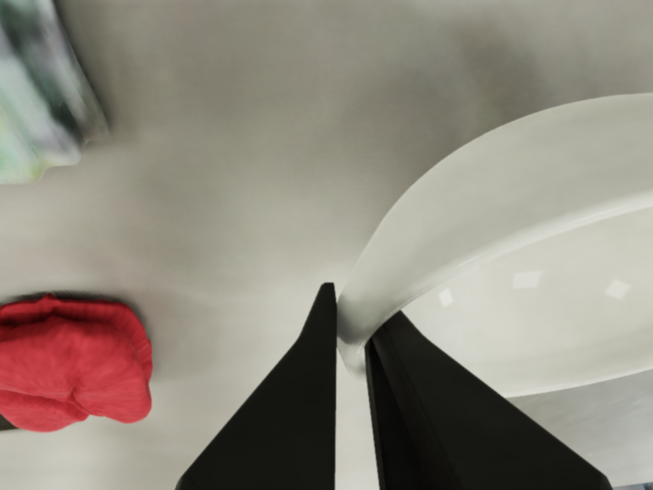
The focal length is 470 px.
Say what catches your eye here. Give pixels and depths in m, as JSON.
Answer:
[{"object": "red towel", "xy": [43, 380], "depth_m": 0.198}]

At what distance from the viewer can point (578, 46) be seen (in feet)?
0.46

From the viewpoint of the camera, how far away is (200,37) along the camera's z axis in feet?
0.40

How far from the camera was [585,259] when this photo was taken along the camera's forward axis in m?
0.16

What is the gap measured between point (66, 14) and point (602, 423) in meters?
0.67

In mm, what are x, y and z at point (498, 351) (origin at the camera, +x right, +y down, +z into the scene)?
(63, 39, 173)

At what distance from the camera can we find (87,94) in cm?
12.4

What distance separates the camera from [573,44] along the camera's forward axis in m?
0.14

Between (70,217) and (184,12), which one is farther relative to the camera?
(70,217)

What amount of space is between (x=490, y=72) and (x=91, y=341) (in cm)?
17.9

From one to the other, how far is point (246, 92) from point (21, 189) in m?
0.09

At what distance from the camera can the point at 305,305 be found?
244mm

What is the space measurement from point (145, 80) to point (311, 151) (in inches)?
2.22

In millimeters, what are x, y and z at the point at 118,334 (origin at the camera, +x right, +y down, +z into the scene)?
(-91, 39, 201)

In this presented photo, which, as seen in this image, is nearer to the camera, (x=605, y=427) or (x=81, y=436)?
(x=81, y=436)

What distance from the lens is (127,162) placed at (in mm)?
151

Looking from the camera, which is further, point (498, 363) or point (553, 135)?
point (498, 363)

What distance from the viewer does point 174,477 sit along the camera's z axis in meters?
0.53
